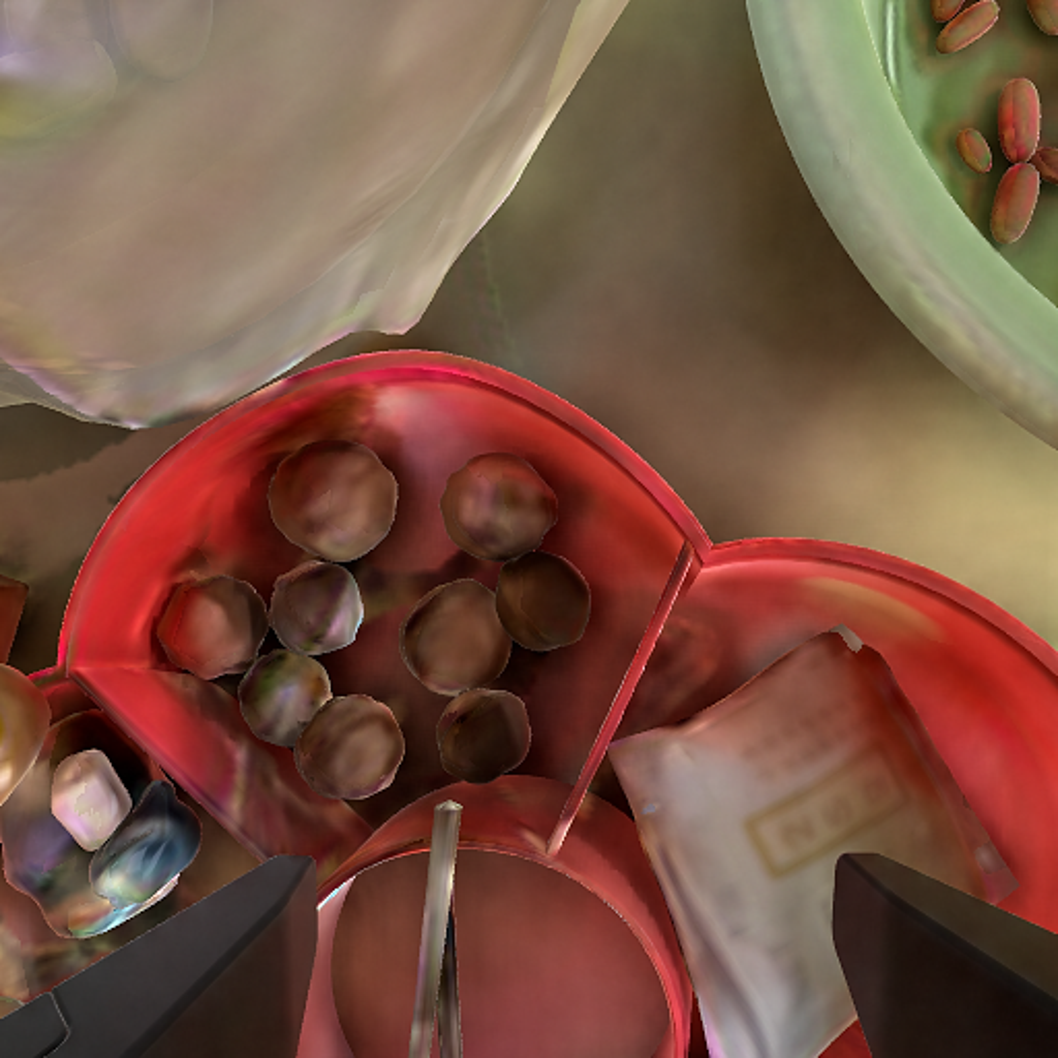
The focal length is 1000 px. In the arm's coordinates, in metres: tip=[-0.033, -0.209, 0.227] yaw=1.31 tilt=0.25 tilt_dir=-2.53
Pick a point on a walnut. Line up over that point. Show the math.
Walnut: at (302, 625)
Where the gripper would land: (642, 692)
Gap right in the image ≈ -0.078 m
Gap up in the image ≈ 0.016 m
Image right, in the arm's axes = (cos(yaw), sin(yaw)) = (cos(1.31), sin(1.31)) = (0.258, 0.966)
Image up, in the arm's axes = (-sin(yaw), cos(yaw)) = (-0.966, 0.258)
Move = gap right × image right + gap up × image up = -0.078 × (0.258, 0.966) + 0.016 × (-0.966, 0.258) = (-0.036, -0.071) m
Goal = tip + move = (-0.033, -0.209) + (-0.036, -0.071) = (-0.069, -0.280) m
Length of the move = √((-0.036)² + (-0.071)²) = 0.080 m
Lined up to begin with (within 0.02 m)? 0.080 ≥ 0.02, so no
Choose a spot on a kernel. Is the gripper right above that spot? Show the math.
Kernel: at (1013, 112)
Where the gripper would land: (642, 692)
Gap right in the image ≈ 0.084 m
Gap up in the image ≈ 0.133 m
Image right, in the arm's axes = (cos(yaw), sin(yaw)) = (cos(1.31), sin(1.31)) = (0.258, 0.966)
Image up, in the arm's axes = (-sin(yaw), cos(yaw)) = (-0.966, 0.258)
Move = gap right × image right + gap up × image up = 0.084 × (0.258, 0.966) + 0.133 × (-0.966, 0.258) = (-0.107, 0.115) m
Goal = tip + move = (-0.033, -0.209) + (-0.107, 0.115) = (-0.140, -0.094) m
Length of the move = √((-0.107)² + 0.115²) = 0.157 m
Lined up (within 0.02 m)? 0.157 ≥ 0.02, so no
